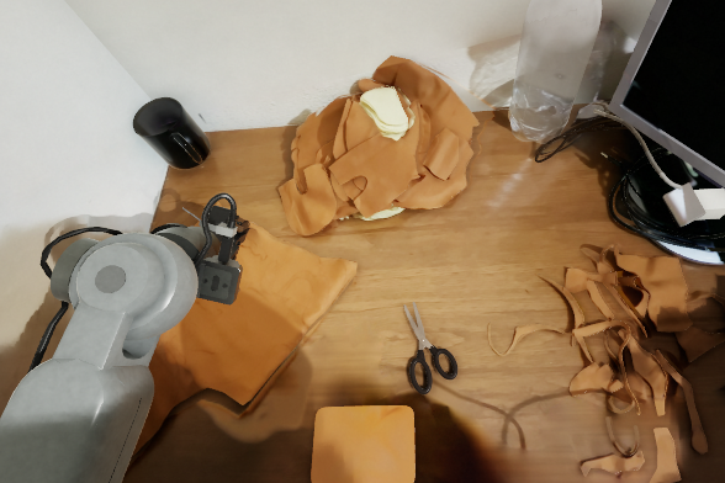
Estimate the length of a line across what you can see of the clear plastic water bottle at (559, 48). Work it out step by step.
Actual size: about 9.8 cm
Opposite edges: (521, 36), (589, 58)
Size in the image = sqrt((589 - 521)^2 + (58 - 36)^2) = 71 px
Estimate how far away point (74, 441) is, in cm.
31.5
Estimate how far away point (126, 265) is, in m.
0.354
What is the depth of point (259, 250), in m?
0.690
